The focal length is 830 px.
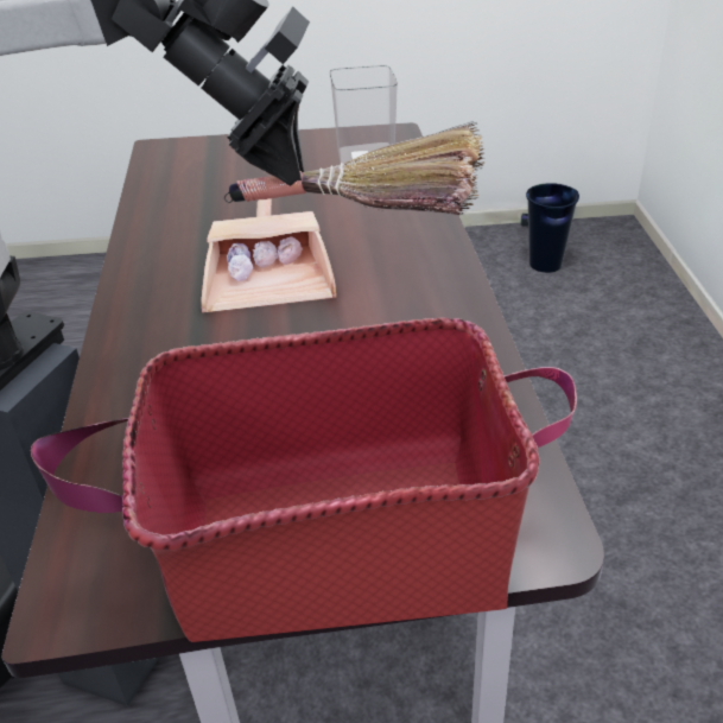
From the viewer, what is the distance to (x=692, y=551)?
173.6 cm

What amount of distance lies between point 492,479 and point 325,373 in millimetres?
219

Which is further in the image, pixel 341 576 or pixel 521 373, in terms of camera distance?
pixel 521 373

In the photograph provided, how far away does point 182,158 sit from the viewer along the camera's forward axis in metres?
1.681

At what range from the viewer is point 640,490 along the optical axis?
73.74 inches

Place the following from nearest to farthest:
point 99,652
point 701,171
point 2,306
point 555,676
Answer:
point 99,652 < point 2,306 < point 555,676 < point 701,171

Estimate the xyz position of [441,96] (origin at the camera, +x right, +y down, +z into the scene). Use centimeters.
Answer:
(25.1, -83.3, 254.4)

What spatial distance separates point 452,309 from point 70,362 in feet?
1.813

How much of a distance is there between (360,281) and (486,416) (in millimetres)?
485

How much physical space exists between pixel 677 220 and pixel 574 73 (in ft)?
1.867

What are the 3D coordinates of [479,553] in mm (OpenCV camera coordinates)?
(112, 180, 780)

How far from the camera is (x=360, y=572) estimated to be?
790 mm

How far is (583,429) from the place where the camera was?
2.037m

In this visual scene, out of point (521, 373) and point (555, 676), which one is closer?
point (521, 373)

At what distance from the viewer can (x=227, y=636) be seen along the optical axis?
83.0cm

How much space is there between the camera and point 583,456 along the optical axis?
1.966 metres

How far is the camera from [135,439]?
2.629 feet

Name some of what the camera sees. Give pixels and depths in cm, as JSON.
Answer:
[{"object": "red basket", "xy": [387, 518], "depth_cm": 74.7}, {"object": "broom", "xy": [435, 165], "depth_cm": 93.0}]
